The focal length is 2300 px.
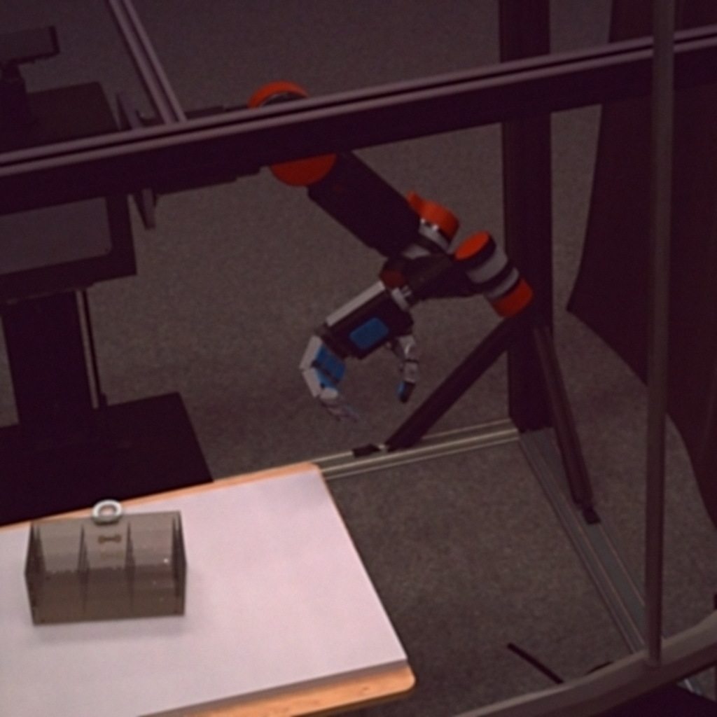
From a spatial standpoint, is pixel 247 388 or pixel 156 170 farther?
pixel 247 388

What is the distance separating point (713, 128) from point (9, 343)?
1502mm

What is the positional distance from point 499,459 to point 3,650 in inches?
65.71

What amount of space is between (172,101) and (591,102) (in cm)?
37.9

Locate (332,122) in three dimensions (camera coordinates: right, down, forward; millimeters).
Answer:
(-22, -208, 2021)

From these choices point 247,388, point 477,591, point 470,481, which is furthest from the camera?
point 247,388

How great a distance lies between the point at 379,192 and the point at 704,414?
124.1 cm

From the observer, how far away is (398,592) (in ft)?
14.941

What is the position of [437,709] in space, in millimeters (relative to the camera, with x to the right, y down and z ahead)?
(146, 651, 4262)

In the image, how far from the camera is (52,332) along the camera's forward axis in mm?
4215

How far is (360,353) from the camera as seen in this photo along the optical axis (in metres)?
3.799

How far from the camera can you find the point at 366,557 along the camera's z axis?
183.17 inches

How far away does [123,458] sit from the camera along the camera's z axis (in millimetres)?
4353

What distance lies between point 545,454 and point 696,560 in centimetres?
45.2

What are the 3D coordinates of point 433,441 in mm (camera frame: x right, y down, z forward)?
(162, 178, 4940)

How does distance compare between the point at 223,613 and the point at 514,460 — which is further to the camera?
the point at 514,460

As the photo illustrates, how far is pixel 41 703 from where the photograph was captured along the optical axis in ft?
11.068

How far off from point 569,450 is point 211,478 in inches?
32.83

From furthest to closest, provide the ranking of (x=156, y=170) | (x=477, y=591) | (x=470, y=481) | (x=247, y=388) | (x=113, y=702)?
(x=247, y=388)
(x=470, y=481)
(x=477, y=591)
(x=113, y=702)
(x=156, y=170)

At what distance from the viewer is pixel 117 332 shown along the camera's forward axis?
213.16 inches

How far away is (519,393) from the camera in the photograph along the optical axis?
4.885 meters

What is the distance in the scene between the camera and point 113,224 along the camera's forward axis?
379.9 centimetres

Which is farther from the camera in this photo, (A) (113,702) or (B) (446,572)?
(B) (446,572)
